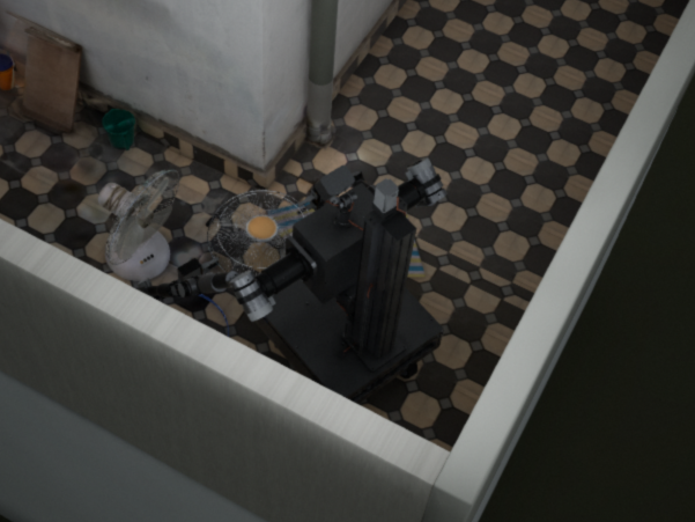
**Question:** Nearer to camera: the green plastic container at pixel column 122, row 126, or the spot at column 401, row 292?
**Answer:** The spot at column 401, row 292

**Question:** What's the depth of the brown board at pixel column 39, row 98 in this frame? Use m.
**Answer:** 4.95m

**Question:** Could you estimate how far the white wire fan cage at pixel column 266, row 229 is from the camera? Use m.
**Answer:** 4.38m

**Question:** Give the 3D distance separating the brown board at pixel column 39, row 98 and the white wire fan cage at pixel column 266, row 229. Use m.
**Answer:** 1.35m

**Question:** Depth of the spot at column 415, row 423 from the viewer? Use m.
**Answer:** 4.31m

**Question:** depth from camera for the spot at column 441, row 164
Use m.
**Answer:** 5.01m

